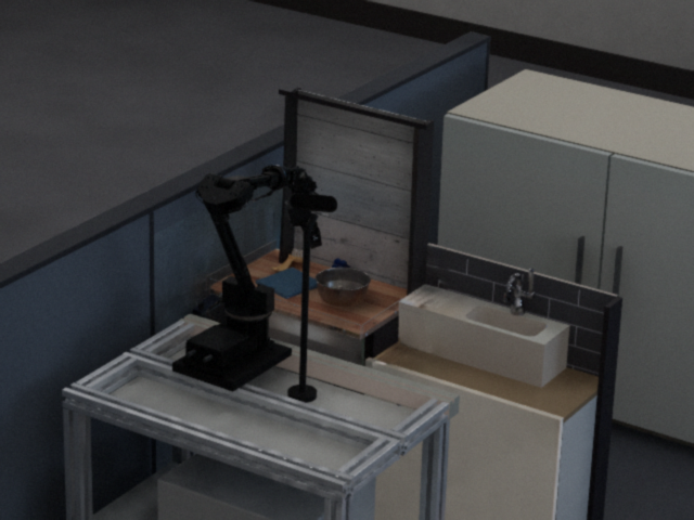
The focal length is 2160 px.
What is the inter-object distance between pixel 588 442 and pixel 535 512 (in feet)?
0.609

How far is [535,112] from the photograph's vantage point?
16.985ft

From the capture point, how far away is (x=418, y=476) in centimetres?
455.8

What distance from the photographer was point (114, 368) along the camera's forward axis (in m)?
4.306

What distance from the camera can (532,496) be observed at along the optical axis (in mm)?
4409

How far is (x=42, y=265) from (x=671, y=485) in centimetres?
162.5

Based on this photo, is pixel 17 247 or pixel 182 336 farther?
pixel 17 247

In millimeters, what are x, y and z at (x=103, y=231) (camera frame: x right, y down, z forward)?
(-492, -58, 4354)

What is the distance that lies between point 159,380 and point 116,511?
307mm

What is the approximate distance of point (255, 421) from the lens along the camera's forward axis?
420.2 centimetres

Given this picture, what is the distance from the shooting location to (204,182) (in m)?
4.172

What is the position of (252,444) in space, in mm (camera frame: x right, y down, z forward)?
(-178, 346, 4037)

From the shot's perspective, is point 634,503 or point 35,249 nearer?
point 35,249

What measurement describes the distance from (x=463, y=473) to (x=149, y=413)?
2.377 ft

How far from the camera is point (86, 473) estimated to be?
430.3 centimetres

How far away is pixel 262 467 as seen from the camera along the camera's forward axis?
13.163ft

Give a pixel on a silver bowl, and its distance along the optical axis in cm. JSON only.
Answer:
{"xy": [341, 282], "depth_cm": 465.8}

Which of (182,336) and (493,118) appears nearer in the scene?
(182,336)
